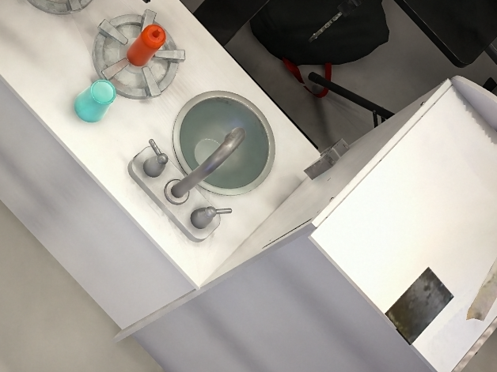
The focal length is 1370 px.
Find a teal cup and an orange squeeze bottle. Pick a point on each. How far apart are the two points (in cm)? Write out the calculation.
Teal cup: at (86, 104), depth ≈ 194.1 cm
Orange squeeze bottle: at (138, 53), depth ≈ 197.6 cm
Gap across the image ≈ 10.5 cm
Depth gap = 197.6 - 194.1 = 3.5 cm
Distance = sqrt(gap across the image^2 + depth gap^2) = sqrt(10.5^2 + 3.5^2) = 11.1 cm
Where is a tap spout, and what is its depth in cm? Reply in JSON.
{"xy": [203, 170], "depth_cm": 187.1}
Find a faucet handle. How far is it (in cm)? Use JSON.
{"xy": [154, 162], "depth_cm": 194.6}
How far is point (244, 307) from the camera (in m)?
1.942
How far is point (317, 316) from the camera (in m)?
1.805
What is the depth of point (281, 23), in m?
2.585
